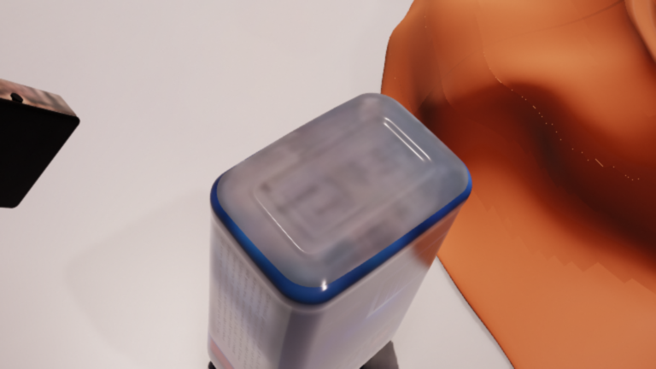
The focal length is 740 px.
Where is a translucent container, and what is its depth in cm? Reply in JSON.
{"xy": [308, 230], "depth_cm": 15.7}
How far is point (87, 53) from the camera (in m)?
0.302
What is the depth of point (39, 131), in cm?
12.1
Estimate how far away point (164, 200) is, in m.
0.267
